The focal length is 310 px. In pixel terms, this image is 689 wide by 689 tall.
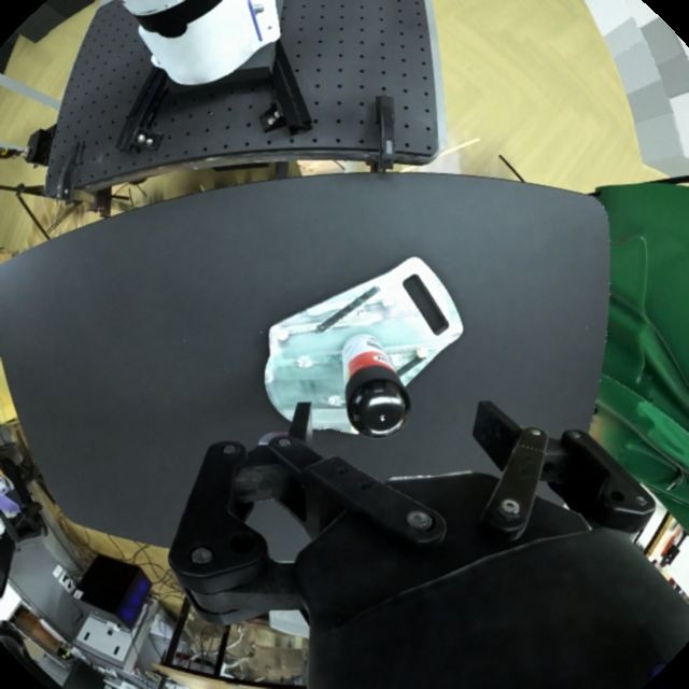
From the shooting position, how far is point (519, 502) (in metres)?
0.067

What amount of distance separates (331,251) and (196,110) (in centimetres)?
29.3

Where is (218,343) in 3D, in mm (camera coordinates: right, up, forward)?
(-180, 1, 423)

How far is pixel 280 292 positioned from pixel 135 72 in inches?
18.42

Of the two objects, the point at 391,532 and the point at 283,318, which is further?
the point at 283,318

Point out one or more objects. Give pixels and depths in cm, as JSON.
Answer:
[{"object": "black lid", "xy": [382, 393], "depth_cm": 22.7}]

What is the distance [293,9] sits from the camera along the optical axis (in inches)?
11.00

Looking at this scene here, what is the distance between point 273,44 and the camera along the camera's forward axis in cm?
26.9

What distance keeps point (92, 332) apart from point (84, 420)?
19.0 cm

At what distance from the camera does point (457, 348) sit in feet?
1.422

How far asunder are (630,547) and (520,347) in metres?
0.469

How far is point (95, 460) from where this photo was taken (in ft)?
1.549

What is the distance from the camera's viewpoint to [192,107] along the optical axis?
0.318 m

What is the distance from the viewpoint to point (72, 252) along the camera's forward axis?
377 mm

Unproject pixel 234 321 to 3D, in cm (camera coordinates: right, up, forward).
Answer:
(-15.3, 3.2, 41.6)

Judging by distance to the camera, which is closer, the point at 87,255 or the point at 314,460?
the point at 314,460

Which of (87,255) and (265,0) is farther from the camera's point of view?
(87,255)

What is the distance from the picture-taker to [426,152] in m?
0.351
